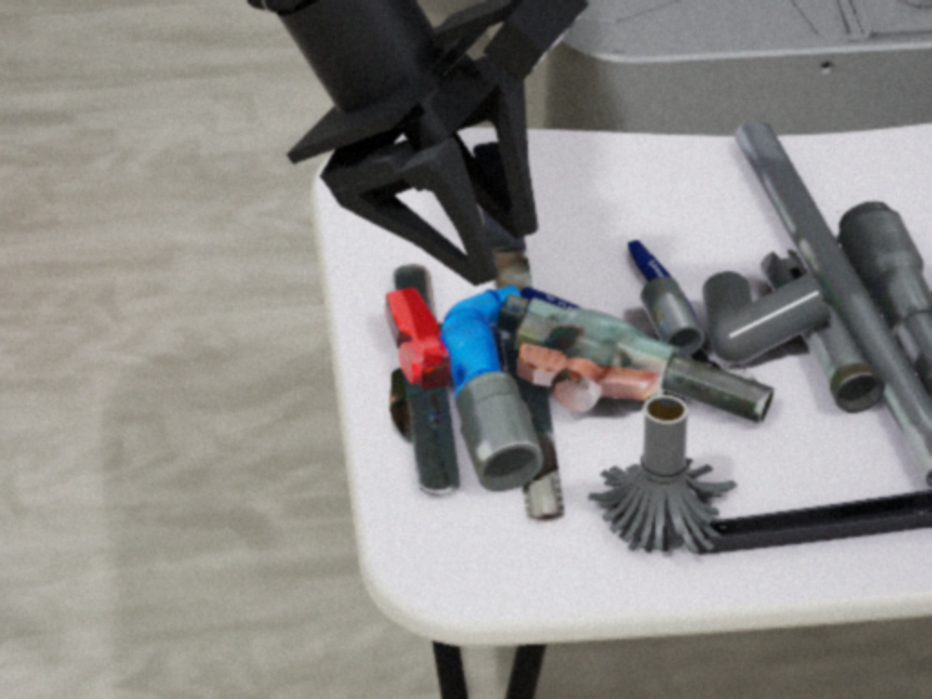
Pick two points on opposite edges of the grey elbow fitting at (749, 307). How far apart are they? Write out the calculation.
Physical size ≈ 6.2 cm
Edges: (708, 328), (812, 276)
Apparent size = √((812 - 708)² + (328 - 276)²) = 116 px
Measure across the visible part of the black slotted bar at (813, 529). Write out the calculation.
Physical size ≈ 1.7 cm
Edges: (810, 508), (815, 542)
Apparent size = √((815 - 810)² + (542 - 508)²) = 34 px
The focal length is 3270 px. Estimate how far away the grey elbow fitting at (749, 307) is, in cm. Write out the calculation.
Distance = focal length × physical size / apparent size = 3270 × 6.2 / 116 = 174.8 cm
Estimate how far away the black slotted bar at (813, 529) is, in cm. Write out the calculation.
Distance = focal length × physical size / apparent size = 3270 × 1.7 / 34 = 163.5 cm
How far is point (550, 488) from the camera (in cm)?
165.4
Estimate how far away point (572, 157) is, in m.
1.87
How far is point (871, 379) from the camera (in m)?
1.71
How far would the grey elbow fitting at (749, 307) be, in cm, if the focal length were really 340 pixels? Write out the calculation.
Distance = focal length × physical size / apparent size = 340 × 6.2 / 116 = 18.2 cm
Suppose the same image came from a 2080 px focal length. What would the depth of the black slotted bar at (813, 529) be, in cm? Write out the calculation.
Distance = focal length × physical size / apparent size = 2080 × 1.7 / 34 = 104.0 cm
